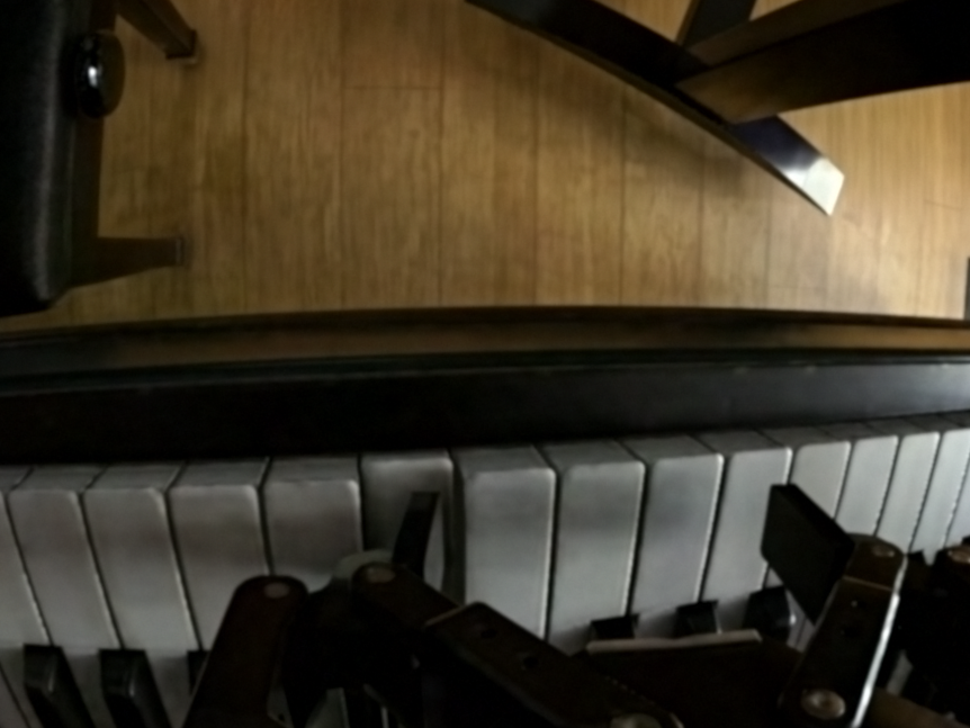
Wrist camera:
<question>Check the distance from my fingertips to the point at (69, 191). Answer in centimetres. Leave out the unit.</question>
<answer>43.8</answer>
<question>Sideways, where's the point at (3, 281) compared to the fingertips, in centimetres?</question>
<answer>left by 36.1</answer>
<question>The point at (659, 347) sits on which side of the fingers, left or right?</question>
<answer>right</answer>
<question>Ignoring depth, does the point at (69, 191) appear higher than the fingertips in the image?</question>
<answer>yes</answer>
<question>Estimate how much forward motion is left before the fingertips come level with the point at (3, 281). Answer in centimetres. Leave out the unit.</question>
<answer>18.8</answer>
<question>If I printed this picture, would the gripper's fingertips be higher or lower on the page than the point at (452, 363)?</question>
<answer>lower</answer>
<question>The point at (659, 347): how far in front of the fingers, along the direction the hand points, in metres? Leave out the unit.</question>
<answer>0.018</answer>
